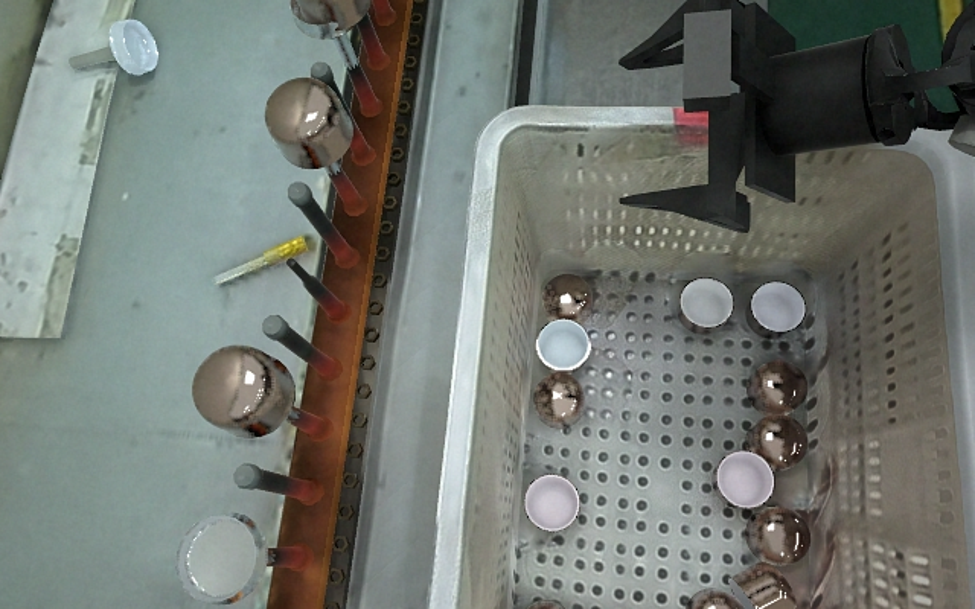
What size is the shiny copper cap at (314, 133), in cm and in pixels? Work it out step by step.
Actual size ≈ 6.3 cm
Edge pixels: (284, 82), (331, 163)
Size in pixels = √((331 - 284)² + (163 - 82)²) = 94 px
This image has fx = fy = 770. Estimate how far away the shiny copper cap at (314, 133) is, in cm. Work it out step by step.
Depth = focal length · actual size / size in pixels = 770 · 6.3 / 94 = 51.6 cm
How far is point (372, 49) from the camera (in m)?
0.719
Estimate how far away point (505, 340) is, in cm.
63.4
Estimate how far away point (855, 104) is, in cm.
40.0
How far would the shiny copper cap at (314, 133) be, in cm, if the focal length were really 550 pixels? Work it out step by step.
Depth = focal length · actual size / size in pixels = 550 · 6.3 / 94 = 36.9 cm
